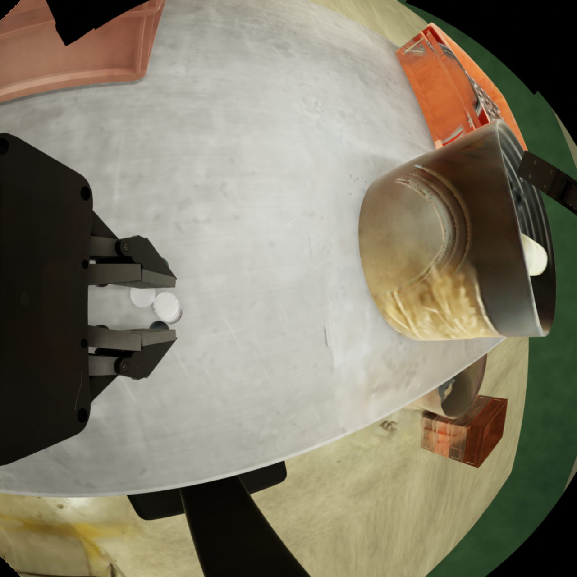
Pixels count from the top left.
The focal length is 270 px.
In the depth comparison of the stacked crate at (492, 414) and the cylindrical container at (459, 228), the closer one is the cylindrical container.
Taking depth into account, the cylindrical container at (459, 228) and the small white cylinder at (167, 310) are 22 centimetres apart.
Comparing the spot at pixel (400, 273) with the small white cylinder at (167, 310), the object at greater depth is the spot at pixel (400, 273).
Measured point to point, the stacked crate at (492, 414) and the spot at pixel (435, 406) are 56 centimetres apart.
